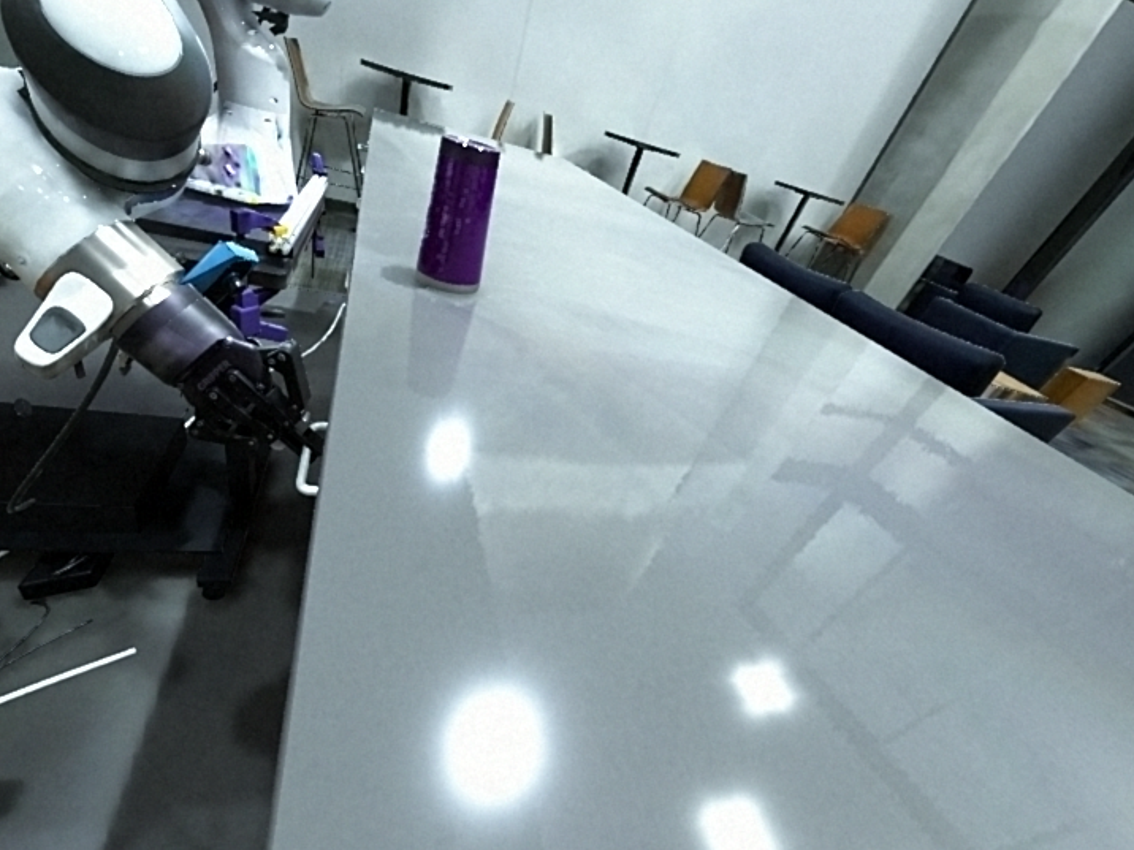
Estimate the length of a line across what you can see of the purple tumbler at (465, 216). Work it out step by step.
Actual span ≈ 7.2 cm
Edges: (427, 209), (489, 221)
Span in pixels = √((489 − 427)² + (221 − 209)²) = 63 px
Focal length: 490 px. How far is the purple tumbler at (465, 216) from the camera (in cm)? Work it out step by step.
Depth = focal length × actual span / span in pixels = 490 × 7.2 / 63 = 56.0 cm
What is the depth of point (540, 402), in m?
0.438
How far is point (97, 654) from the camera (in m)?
1.014
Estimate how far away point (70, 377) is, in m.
1.662
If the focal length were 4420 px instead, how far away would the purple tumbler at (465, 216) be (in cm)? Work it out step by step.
Depth = focal length × actual span / span in pixels = 4420 × 7.2 / 63 = 505.1 cm
